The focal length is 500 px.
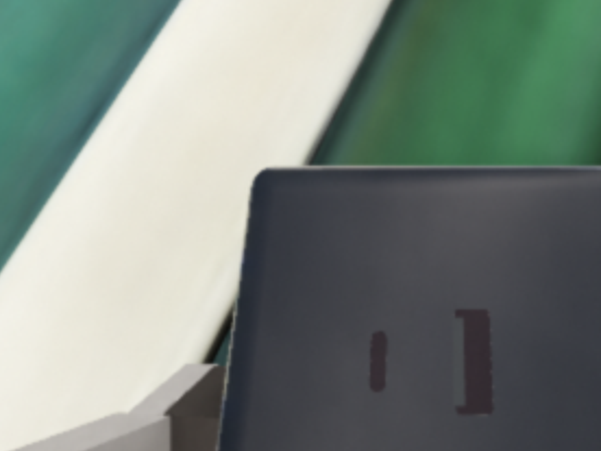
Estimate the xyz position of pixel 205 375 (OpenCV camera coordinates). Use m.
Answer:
(-0.012, 0.023, 0.091)

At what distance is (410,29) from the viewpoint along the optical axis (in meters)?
0.140

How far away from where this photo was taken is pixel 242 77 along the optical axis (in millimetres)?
138

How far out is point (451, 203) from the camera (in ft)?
0.220

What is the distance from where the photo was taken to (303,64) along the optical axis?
0.448 ft

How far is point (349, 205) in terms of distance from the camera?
71 millimetres

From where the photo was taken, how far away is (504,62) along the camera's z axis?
136 millimetres

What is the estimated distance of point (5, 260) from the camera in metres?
0.145

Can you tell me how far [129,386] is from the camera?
5.17 inches

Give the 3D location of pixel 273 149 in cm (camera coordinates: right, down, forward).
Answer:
(-0.4, -2.1, 13.4)

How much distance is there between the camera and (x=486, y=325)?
6.2 centimetres

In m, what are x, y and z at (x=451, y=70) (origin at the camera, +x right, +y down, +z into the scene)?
(0.046, -0.047, 0.137)
